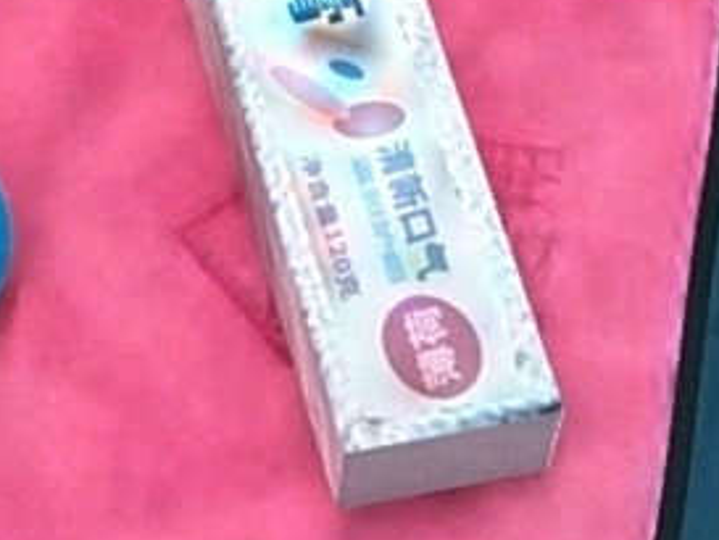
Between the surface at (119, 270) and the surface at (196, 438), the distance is 2.2 inches.
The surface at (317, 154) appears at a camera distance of 36.2 inches.
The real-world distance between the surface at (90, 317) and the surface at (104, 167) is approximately 1.9 inches.
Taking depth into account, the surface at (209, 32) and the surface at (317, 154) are 2.3 inches apart.
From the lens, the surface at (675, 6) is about 39.0 inches away.
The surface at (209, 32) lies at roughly 37.5 inches from the camera.
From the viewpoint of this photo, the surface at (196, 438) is 36.3 inches away.
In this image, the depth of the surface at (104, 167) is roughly 37.7 inches.
